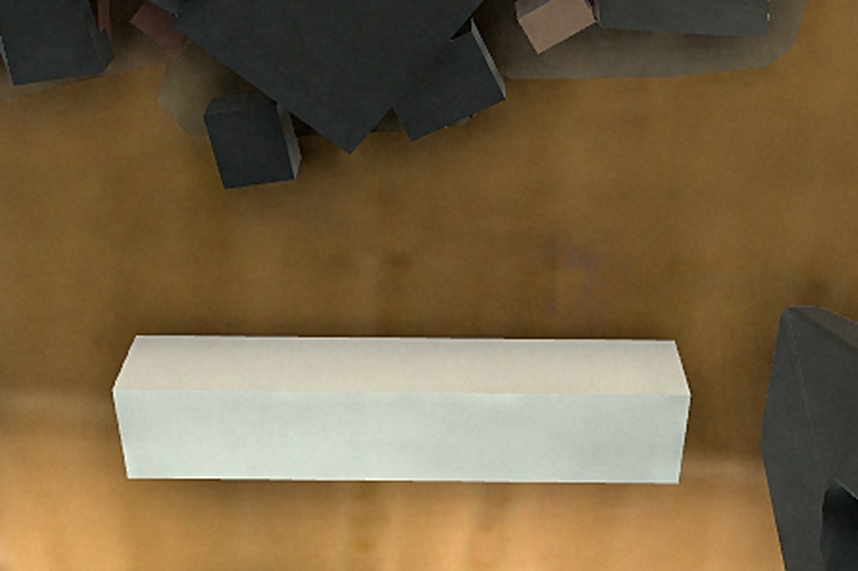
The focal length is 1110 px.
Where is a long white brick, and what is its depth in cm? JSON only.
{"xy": [464, 438], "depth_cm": 9.6}
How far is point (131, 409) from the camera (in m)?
0.095
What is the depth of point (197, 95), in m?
0.089
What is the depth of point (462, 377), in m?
0.095
